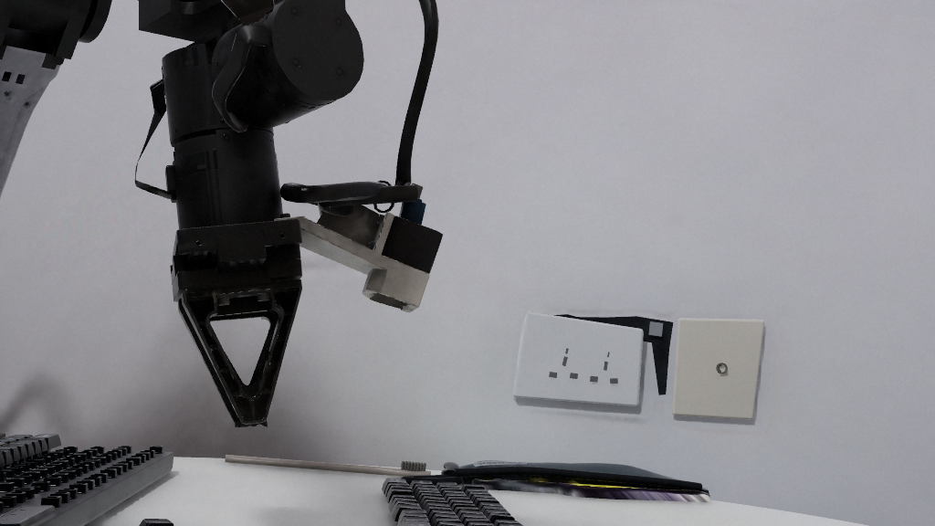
| depth of the cream wall plate | 4 feet |
| camera depth of the white wall socket | 4 feet |
